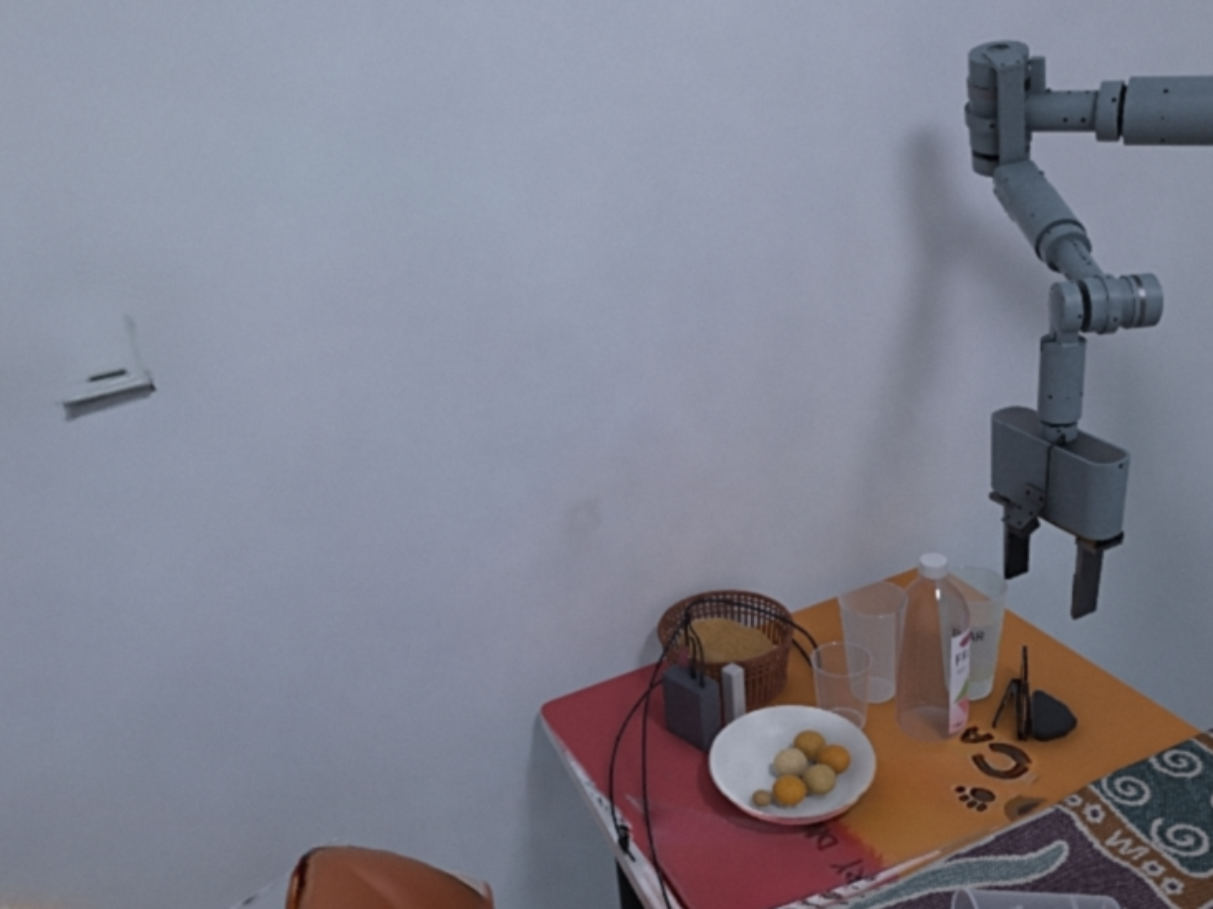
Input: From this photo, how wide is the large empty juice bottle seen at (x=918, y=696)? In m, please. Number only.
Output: 0.08
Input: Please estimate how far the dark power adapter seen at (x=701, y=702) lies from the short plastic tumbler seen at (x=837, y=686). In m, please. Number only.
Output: 0.16
